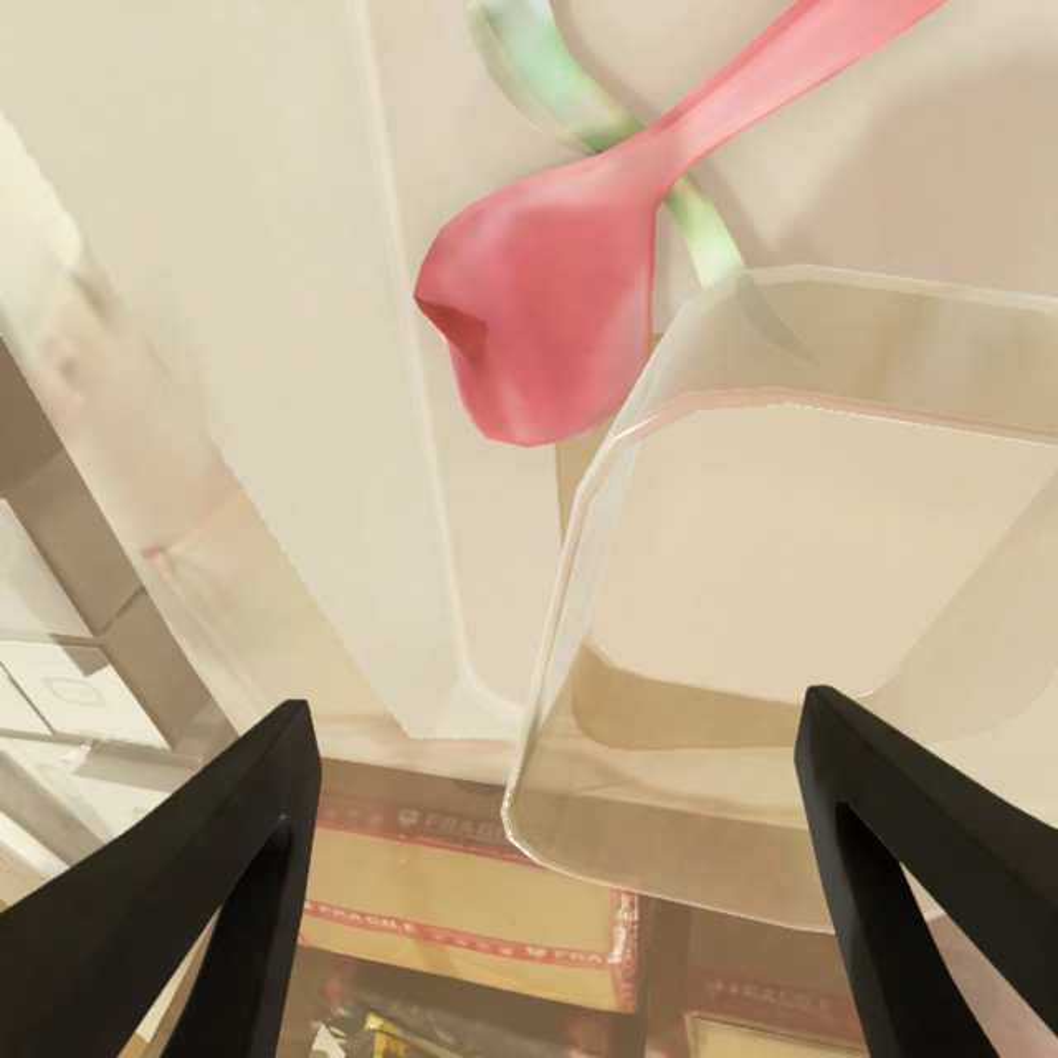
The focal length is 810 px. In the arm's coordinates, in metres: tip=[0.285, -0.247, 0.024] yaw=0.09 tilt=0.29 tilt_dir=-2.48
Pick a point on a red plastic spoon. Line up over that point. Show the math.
Red plastic spoon: at (538, 334)
Spot straight below the gripper: (601, 550)
Error right in the image ≈ -0.012 m
Error up in the image ≈ 0.035 m
Image right, in the arm's axes = (cos(yaw), sin(yaw)) = (cos(0.09), sin(0.09)) = (0.996, 0.090)
Image up, in the arm's axes = (-sin(yaw), cos(yaw)) = (-0.090, 0.996)
Move = error right × image right + error up × image up = -0.012 × (0.996, 0.090) + 0.035 × (-0.090, 0.996) = (-0.015, 0.034) m
Goal = tip + move = (0.285, -0.247) + (-0.015, 0.034) = (0.270, -0.213) m
Length of the move = √((-0.015)² + 0.034²) = 0.037 m
Lined up before the move (within 0.02 m)? 0.037 ≥ 0.02, so no
